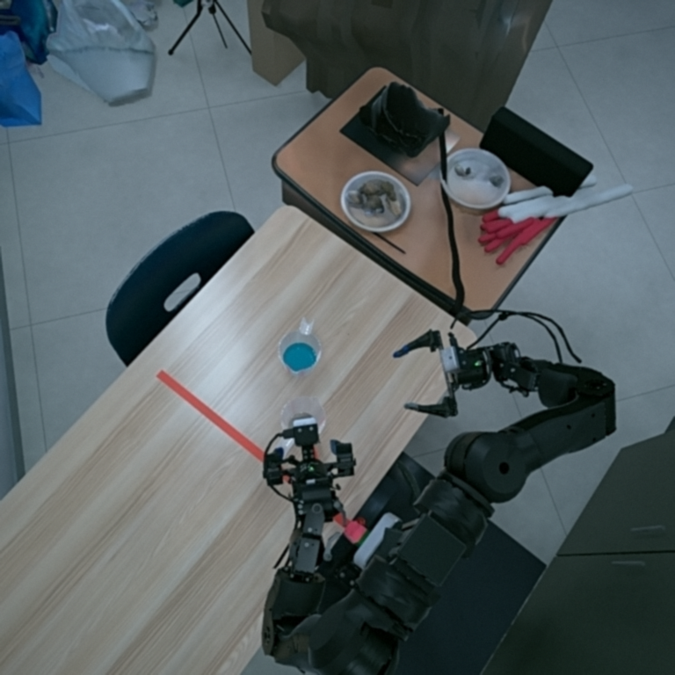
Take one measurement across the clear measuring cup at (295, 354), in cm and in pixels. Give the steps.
Physical span ≈ 9.7 cm
Edges: (284, 366), (315, 336)
Apparent span = √((315 − 284)² + (366 − 336)²) = 43 px
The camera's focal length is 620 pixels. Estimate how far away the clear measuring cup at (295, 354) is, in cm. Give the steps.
Distance = focal length × physical span ÷ apparent span = 620 × 9.7 ÷ 43 = 139.9 cm
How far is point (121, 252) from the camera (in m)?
2.310
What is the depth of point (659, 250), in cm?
246.7
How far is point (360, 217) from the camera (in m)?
1.554
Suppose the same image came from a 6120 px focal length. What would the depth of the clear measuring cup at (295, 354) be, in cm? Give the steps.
Distance = focal length × physical span ÷ apparent span = 6120 × 9.7 ÷ 43 = 1380.6 cm
